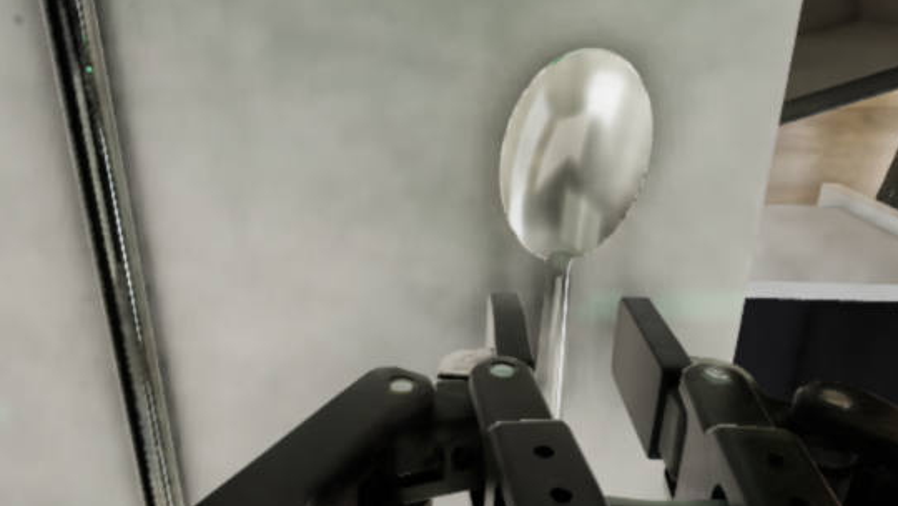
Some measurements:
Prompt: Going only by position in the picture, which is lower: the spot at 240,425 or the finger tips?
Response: the spot at 240,425

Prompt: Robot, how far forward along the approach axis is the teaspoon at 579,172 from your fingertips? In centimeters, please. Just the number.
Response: 0.7

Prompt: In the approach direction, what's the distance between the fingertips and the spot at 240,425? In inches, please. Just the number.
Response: 0.3

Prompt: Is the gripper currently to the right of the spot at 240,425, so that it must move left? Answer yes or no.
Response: yes

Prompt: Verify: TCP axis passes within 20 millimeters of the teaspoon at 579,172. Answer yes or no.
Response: no

